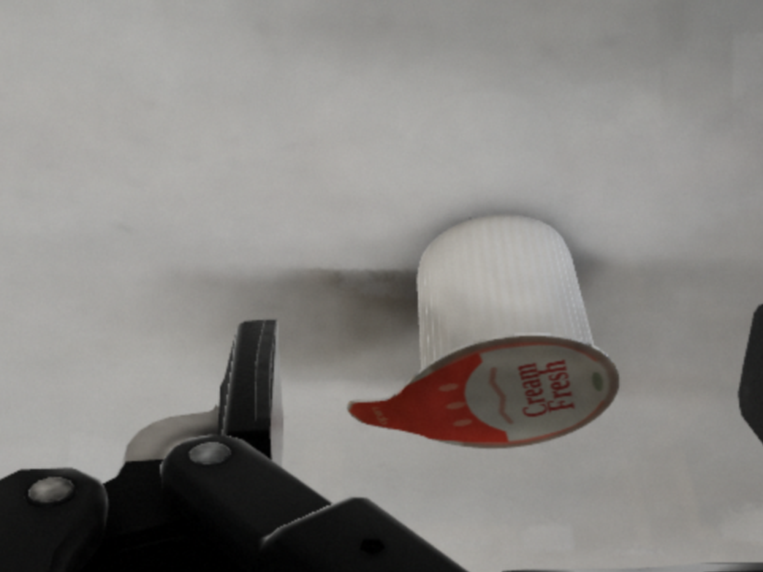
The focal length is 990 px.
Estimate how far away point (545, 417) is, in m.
0.171
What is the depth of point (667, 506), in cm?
27.1
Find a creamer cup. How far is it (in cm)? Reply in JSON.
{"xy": [478, 393], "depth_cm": 16.4}
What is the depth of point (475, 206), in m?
0.169
